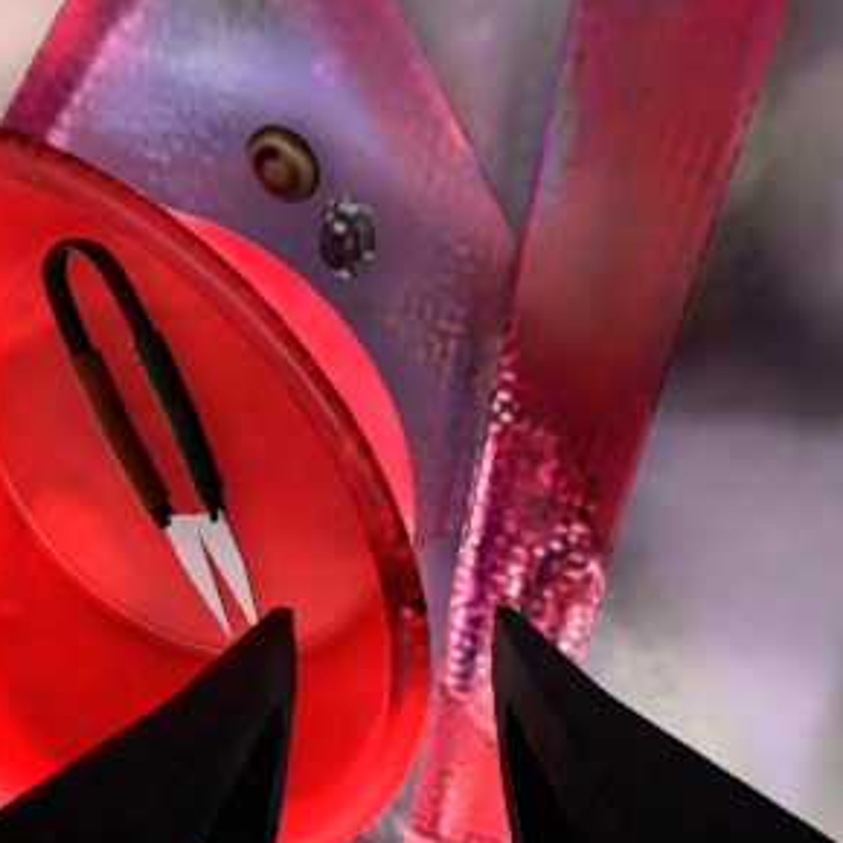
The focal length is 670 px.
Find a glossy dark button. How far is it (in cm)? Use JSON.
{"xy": [347, 222], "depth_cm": 12.2}
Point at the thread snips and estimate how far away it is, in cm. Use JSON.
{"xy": [123, 440], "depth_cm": 15.9}
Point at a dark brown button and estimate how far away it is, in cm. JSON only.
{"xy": [283, 146], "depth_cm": 12.1}
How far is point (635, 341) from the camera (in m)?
0.119
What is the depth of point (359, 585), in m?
0.163
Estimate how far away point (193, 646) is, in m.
0.189
